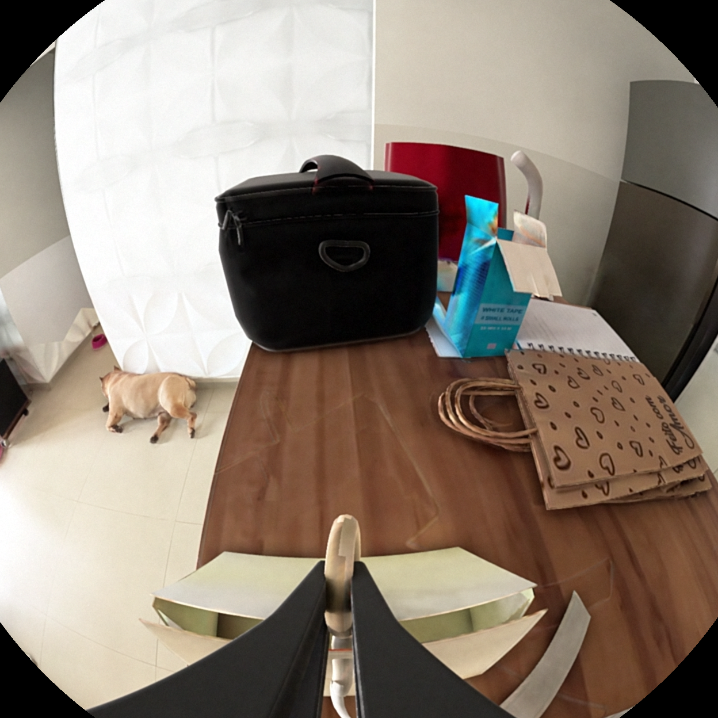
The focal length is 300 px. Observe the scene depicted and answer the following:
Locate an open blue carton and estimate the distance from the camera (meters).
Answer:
[488,302], 0.243 meters

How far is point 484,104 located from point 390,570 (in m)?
1.31

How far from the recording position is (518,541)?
140 mm

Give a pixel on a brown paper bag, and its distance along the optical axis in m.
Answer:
(599, 491), 0.143 m

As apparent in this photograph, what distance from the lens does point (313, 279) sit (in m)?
0.24

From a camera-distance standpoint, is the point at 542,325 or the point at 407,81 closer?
the point at 542,325

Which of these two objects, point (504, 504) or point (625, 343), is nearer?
point (504, 504)

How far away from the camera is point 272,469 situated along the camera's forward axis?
0.599ft

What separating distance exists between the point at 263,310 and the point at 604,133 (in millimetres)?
1636

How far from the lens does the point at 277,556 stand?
0.449 feet

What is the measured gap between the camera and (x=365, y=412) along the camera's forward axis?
0.22 metres

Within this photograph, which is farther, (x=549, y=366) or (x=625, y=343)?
(x=625, y=343)

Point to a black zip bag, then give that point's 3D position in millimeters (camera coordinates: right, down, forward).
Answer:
[324, 237], at (-27, -95, 224)

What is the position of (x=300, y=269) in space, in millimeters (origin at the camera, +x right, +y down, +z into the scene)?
(-47, -72, 234)

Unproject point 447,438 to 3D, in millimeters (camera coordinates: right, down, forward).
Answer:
(63, 56, 204)

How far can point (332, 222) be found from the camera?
219 millimetres

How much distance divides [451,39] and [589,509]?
52.53 inches

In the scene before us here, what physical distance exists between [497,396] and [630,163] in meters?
1.55

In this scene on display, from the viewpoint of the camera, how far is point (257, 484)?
17.3cm

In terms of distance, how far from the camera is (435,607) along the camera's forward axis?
2.74 inches
